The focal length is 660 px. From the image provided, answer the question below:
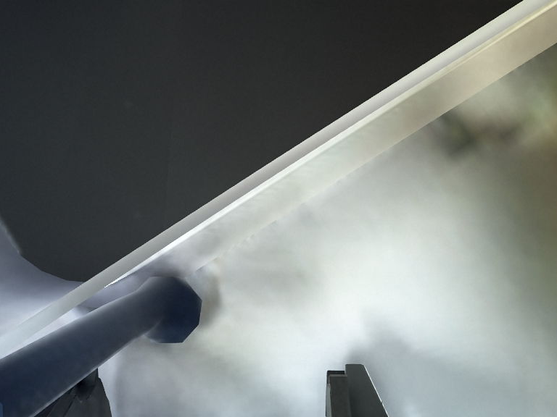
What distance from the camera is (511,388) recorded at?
0.350 ft

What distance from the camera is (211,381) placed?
110 mm

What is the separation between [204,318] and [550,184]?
60 mm

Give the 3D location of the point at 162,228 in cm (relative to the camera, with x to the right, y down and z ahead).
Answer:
(-1.9, 0.3, 10.7)

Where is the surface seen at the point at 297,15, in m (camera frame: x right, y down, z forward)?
(0.003, -0.030, 0.103)

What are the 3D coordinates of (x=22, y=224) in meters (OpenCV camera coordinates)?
(-0.042, 0.003, 0.109)

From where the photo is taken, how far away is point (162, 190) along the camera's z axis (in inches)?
4.19

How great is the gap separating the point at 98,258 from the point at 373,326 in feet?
0.152

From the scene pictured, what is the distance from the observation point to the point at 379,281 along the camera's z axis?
0.107m

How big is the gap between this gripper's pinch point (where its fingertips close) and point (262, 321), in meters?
0.014

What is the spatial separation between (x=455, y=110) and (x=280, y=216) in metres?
0.033

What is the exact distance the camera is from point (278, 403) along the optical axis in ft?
0.360

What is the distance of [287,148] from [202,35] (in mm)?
22

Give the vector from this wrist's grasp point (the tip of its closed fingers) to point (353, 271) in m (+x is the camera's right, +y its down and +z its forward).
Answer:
(0.021, -0.017, 0.008)

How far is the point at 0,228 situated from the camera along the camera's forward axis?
4.13 inches

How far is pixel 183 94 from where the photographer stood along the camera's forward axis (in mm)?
105

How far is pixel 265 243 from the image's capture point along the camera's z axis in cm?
10.8

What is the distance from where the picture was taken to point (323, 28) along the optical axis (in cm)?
10.3

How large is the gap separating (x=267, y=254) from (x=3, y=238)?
4.1 centimetres

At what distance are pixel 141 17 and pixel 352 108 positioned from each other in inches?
1.44

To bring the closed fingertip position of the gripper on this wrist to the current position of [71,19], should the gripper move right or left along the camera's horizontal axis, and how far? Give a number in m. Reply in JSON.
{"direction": "left", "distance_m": 0.024}
